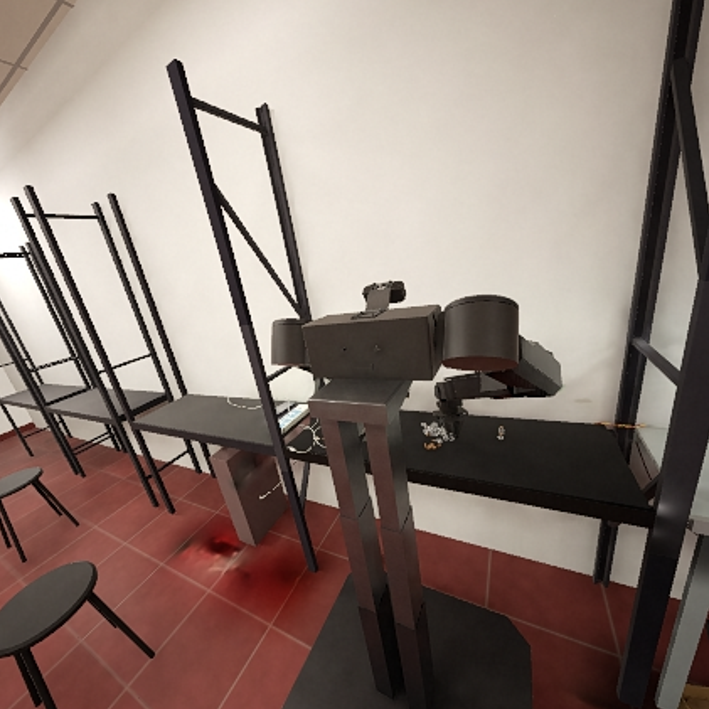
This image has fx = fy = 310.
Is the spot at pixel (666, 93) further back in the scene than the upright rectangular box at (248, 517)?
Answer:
No.
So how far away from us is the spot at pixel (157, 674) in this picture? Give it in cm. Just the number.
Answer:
107
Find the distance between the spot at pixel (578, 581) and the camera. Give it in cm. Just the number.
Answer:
127
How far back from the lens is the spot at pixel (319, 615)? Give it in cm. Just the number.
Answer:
123
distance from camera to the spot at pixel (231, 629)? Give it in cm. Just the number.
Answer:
121
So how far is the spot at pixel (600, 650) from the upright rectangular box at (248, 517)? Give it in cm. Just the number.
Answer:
151
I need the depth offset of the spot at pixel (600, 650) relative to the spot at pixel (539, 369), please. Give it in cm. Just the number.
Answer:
39
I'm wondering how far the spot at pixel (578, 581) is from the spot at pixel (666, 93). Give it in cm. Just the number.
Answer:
162
